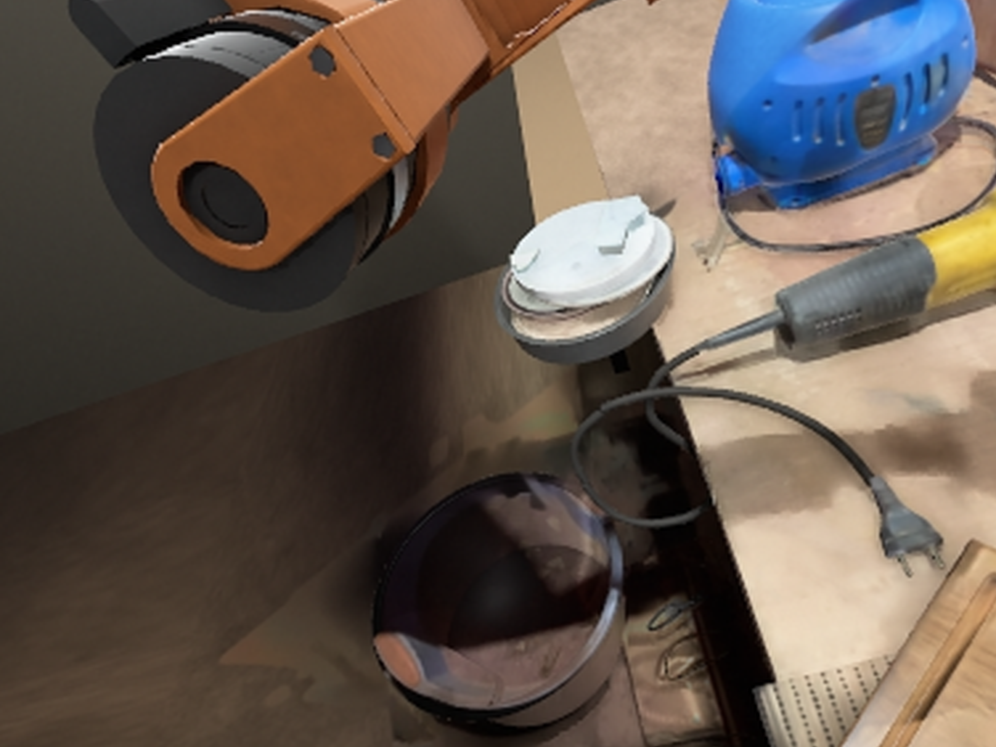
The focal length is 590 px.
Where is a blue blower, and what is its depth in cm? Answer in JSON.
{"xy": [798, 80], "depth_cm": 52.3}
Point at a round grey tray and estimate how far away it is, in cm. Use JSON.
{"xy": [568, 350], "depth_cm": 54.9}
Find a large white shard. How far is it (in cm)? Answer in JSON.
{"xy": [629, 207], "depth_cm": 57.8}
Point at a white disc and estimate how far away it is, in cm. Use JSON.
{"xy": [562, 282], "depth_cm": 55.6}
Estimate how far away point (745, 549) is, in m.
0.405
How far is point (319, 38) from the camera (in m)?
0.116
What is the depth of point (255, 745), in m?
1.406
